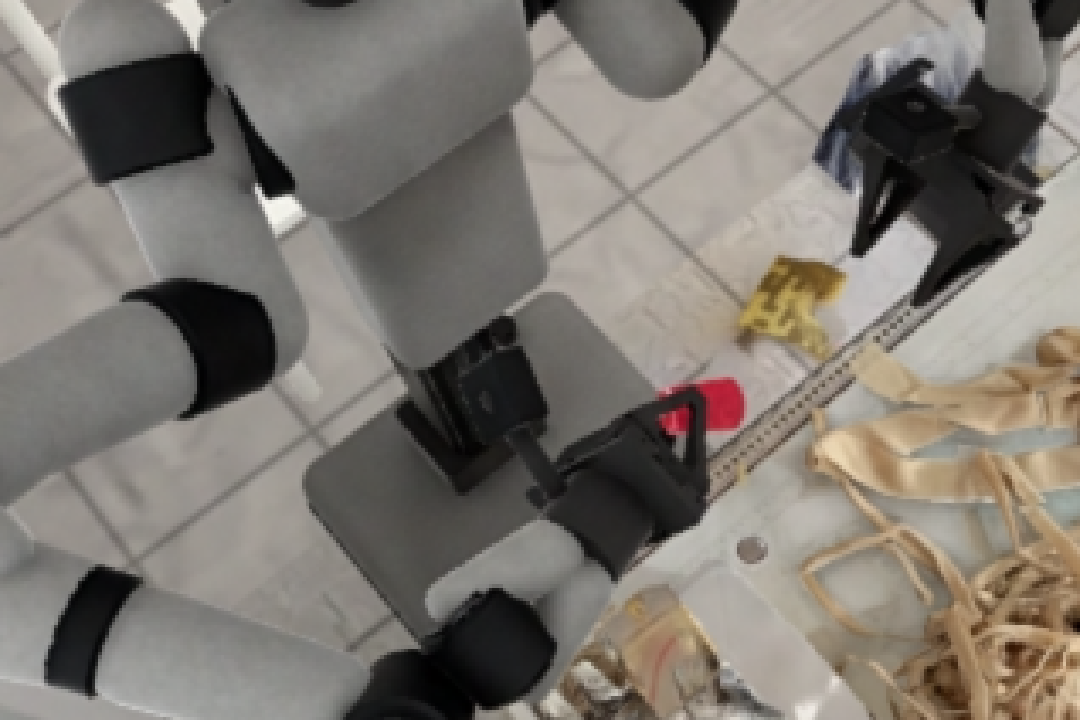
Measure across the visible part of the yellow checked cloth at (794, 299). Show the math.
True size: about 13.9 cm
Edge pixels: (757, 286), (838, 314)
Size in the image = sqrt((838 - 757)^2 + (314 - 286)^2) = 86 px
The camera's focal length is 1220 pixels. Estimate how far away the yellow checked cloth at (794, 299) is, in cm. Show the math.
Depth = focal length * true size / size in the image = 1220 * 13.9 / 86 = 197.2 cm
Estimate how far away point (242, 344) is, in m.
0.78
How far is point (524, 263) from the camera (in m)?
1.10
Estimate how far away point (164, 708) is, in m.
0.60
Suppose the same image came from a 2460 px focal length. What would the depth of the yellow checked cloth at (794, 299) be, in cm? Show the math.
Depth = focal length * true size / size in the image = 2460 * 13.9 / 86 = 397.6 cm
